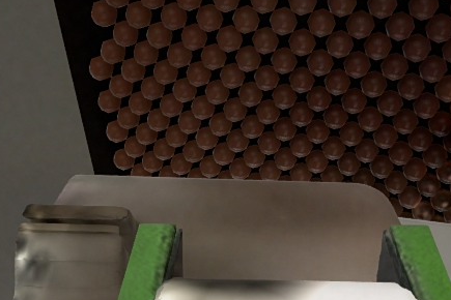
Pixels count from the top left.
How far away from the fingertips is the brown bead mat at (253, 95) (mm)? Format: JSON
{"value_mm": 326}
